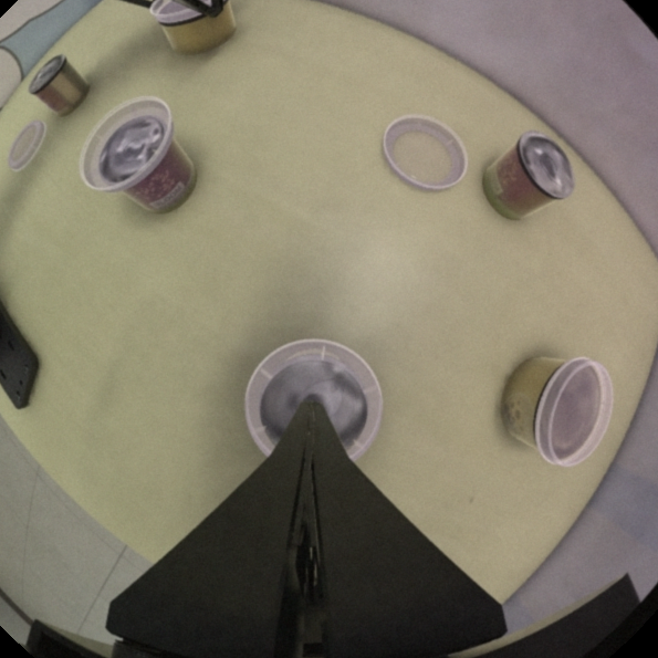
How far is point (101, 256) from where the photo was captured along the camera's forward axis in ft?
0.68

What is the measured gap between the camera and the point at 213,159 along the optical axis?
0.692ft

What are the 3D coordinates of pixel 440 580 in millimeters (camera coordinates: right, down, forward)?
(14, 32, 27)

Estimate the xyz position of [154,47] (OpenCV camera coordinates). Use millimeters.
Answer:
(-204, -332, 204)

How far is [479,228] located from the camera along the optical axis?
0.22 metres

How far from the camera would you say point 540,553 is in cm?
23.1

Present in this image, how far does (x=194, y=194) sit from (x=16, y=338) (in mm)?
238

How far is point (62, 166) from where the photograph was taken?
202 millimetres

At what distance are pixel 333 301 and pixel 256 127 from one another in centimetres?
16.2

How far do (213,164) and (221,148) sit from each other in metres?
0.02

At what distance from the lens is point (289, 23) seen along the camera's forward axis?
212mm

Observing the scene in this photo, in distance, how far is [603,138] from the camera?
0.18m

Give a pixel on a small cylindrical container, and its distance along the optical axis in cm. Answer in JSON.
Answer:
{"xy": [73, 92], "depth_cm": 17.9}

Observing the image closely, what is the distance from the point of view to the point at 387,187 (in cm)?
21.8

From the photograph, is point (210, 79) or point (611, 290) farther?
point (611, 290)

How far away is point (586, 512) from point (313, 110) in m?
0.52
